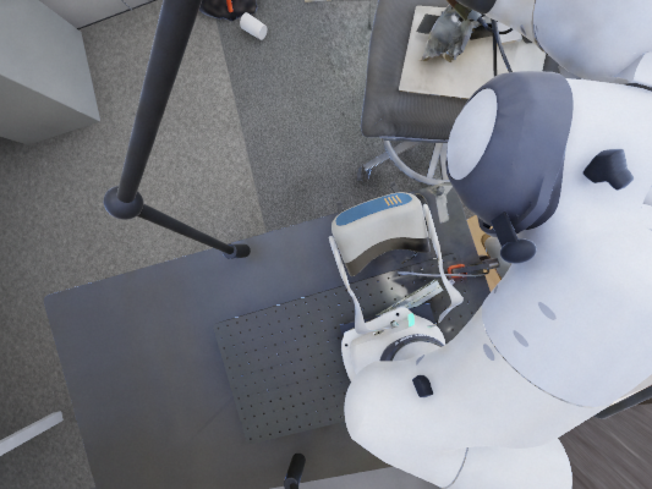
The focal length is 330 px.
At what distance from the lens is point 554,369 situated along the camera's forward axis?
226mm

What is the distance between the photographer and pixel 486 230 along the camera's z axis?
0.265m

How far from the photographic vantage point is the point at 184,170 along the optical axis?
1659 mm

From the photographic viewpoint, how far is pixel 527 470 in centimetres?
33.6

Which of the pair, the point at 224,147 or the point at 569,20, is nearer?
the point at 569,20

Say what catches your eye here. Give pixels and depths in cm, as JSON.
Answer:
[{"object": "light grey cloth", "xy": [444, 44], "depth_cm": 72.9}, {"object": "white cylinder", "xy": [255, 26], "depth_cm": 155.0}, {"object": "clamp", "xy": [494, 264], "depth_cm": 69.8}, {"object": "grey chair", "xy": [392, 117], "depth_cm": 78.1}, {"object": "silver aluminium profile", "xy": [416, 296], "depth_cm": 72.6}]

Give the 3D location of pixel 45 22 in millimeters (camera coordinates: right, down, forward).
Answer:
(-1304, -1032, 1522)

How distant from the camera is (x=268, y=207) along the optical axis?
160.0cm

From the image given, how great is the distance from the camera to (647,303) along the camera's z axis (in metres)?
0.188

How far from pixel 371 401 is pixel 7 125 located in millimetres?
2110

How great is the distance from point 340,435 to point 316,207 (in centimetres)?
101.3

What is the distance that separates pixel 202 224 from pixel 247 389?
1.050 meters

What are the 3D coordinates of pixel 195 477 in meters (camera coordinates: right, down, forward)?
(-0.332, 0.588, 0.829)

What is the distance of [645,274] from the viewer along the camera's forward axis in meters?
0.191

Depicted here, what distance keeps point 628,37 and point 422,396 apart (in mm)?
320

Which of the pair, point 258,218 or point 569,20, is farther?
point 258,218

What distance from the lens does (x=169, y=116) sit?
5.486ft

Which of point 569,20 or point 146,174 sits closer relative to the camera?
point 569,20
